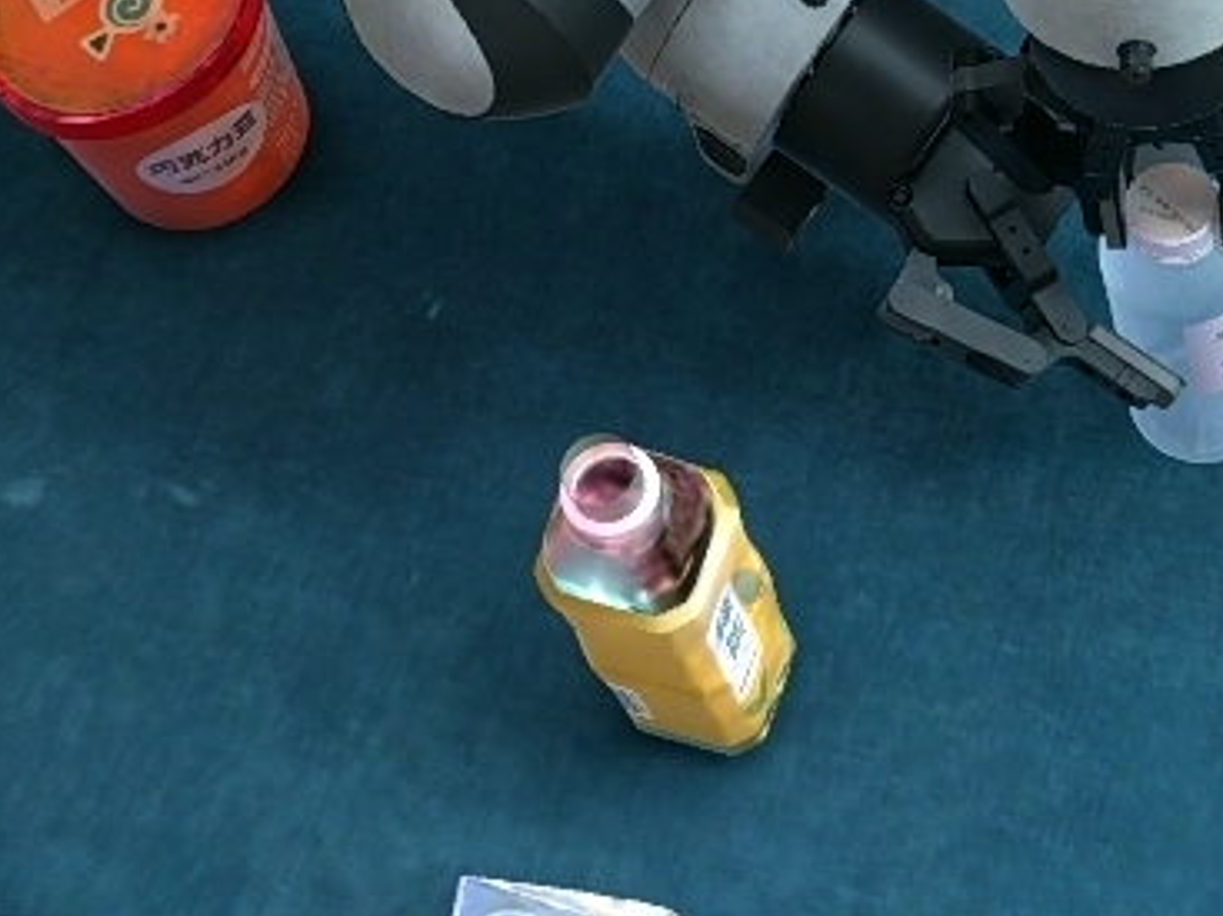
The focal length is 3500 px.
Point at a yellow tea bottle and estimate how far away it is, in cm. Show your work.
Location: (661, 651)
Edges: (576, 637), (752, 549)
Apparent size = √((752 - 576)² + (637 - 549)²) = 197 px
Real size ≈ 6.8 cm
Distance = focal length × real size / apparent size = 3500 × 6.8 / 197 = 120.8 cm
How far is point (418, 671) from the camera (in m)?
1.324
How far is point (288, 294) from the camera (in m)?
1.413
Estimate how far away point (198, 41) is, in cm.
134.1
